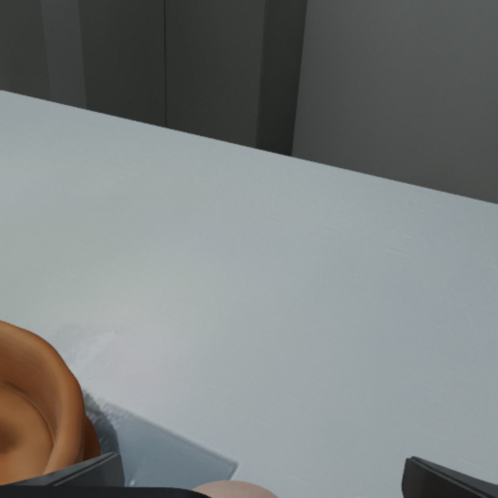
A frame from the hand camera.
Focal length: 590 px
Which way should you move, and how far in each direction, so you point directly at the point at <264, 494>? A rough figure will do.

0.00m right and 0.12m down

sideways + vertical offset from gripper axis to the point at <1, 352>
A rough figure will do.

0.18m left and 0.14m down

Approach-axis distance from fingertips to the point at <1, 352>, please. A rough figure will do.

~0.20m

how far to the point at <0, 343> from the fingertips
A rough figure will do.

~0.30m

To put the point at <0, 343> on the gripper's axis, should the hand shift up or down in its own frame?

down

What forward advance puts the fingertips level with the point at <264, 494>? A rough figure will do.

~0.08m

